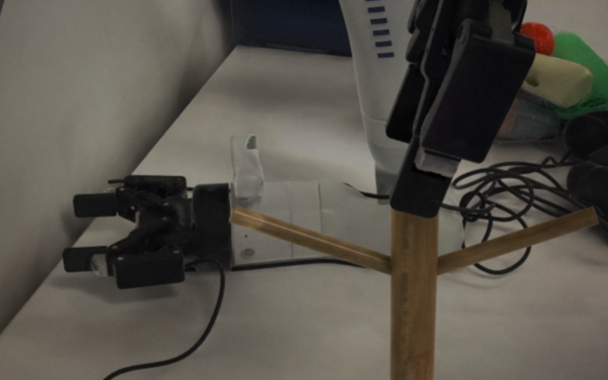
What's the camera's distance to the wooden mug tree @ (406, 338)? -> About 646 mm
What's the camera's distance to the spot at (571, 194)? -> About 1233 mm
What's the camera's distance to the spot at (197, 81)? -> About 1539 mm
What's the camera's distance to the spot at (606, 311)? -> About 1109 mm
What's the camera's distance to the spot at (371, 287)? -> About 1149 mm
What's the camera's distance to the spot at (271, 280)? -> About 1163 mm
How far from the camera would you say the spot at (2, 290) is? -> About 1131 mm
